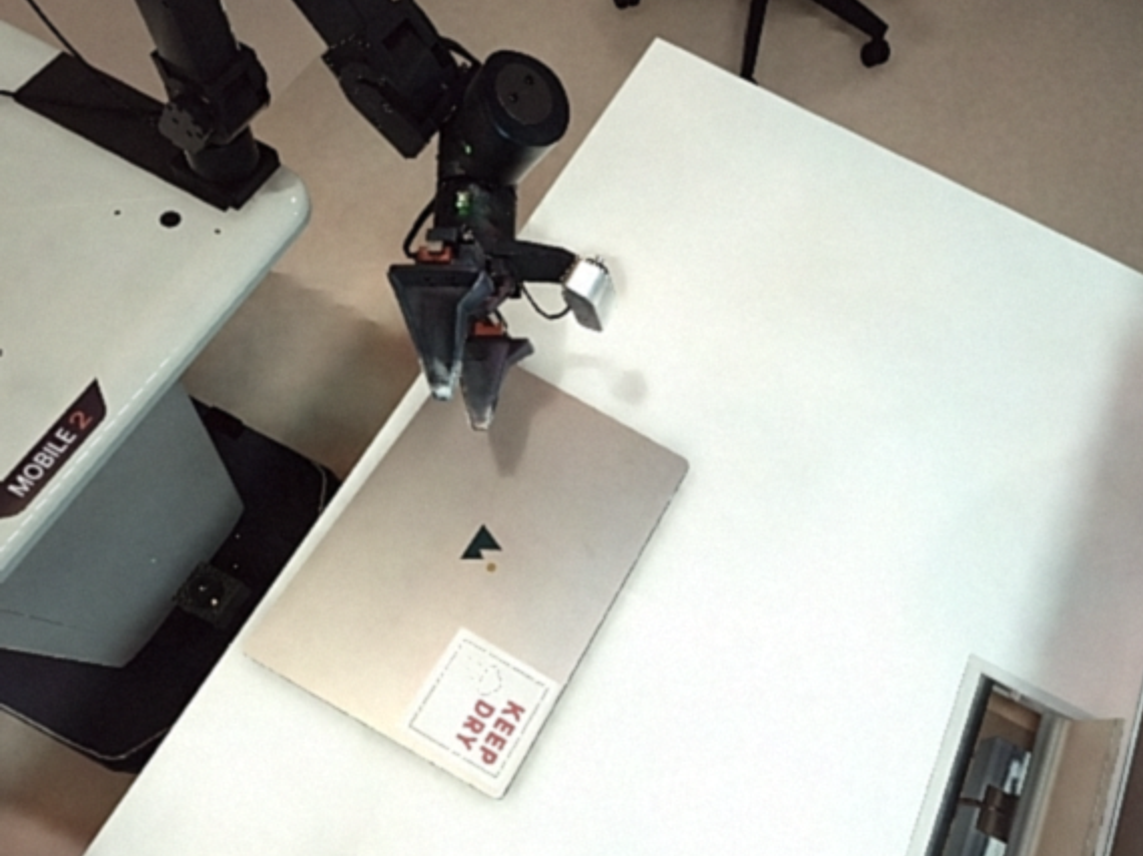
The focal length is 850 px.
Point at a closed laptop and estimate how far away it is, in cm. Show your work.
Location: (402, 590)
Edge pixels: (369, 727), (561, 389)
Size in pixels = sqrt((561 - 369)^2 + (727 - 389)^2) = 389 px
Real size: about 32.1 cm
Distance from the camera = focal length * real size / size in pixels = 850 * 32.1 / 389 = 70.1 cm
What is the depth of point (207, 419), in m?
1.328
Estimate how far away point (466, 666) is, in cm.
65.9
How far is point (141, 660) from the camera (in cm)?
121.9
